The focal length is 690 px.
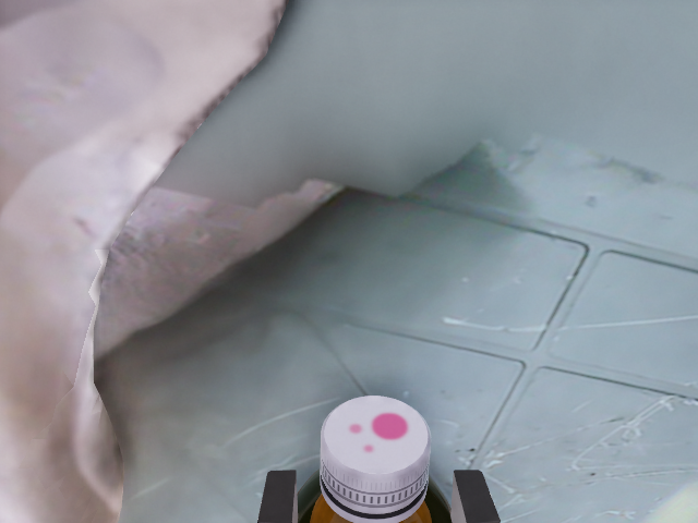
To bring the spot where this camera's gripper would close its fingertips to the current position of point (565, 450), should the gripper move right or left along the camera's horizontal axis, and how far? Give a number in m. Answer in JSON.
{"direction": "right", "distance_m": 0.062}

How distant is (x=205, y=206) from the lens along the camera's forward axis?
16.9cm

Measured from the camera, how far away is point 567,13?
5.70 inches

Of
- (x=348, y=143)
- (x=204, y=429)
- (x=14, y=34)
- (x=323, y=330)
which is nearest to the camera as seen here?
(x=14, y=34)

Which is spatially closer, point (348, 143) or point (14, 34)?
point (14, 34)

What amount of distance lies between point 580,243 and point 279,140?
8.0 centimetres

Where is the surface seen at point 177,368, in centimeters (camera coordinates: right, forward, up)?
(-4.9, 19.7, -3.1)

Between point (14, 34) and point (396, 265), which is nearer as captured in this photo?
point (14, 34)

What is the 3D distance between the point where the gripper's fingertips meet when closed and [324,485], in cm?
1.4

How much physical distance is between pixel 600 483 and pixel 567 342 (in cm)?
6.4

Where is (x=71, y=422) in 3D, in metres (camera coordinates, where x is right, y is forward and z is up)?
(-0.073, 0.181, -0.042)

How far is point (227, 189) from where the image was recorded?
166 millimetres

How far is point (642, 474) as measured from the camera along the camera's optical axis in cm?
22.5

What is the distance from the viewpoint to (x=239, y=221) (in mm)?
171

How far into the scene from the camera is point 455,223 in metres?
0.172

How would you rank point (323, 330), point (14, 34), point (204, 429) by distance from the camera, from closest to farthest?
1. point (14, 34)
2. point (323, 330)
3. point (204, 429)

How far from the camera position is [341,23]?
145mm

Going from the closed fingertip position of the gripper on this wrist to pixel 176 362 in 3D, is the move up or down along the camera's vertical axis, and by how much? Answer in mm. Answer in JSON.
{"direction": "up", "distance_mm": 33}

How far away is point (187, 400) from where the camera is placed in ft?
0.669

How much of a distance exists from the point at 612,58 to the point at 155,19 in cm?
9.7

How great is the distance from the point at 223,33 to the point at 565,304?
112 mm

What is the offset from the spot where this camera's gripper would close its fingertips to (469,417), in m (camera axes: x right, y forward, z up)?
(0.030, 0.032, 0.014)

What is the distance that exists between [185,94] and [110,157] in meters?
0.024

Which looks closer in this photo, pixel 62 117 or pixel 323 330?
pixel 62 117

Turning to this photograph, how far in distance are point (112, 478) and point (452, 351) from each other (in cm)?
10.3

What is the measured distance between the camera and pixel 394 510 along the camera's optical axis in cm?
17.3

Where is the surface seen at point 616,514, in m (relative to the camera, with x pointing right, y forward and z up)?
(0.092, 0.236, -0.087)
